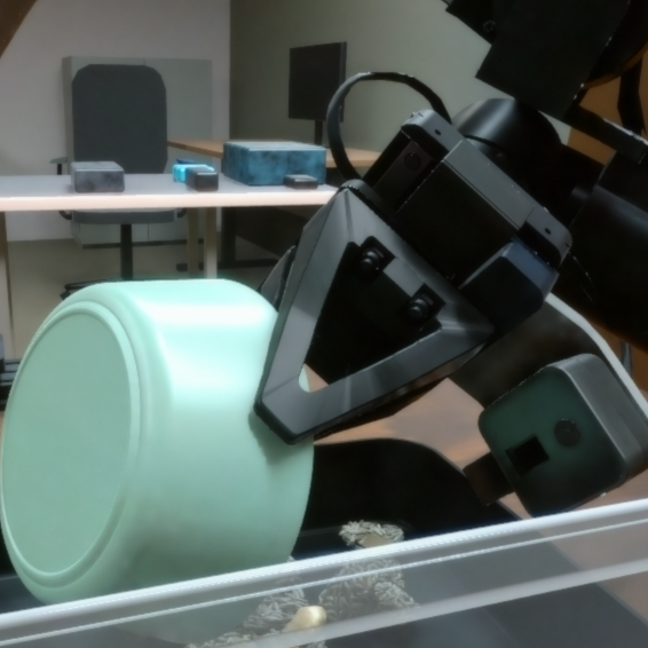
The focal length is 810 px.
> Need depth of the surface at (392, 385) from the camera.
~9.3 inches.
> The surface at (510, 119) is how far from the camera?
~13.3 inches.
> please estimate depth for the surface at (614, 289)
~12.6 inches.
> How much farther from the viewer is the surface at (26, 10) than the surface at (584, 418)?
~6.7 inches.
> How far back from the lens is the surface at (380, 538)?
~15.0 inches.
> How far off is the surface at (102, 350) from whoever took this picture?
~8.9 inches.
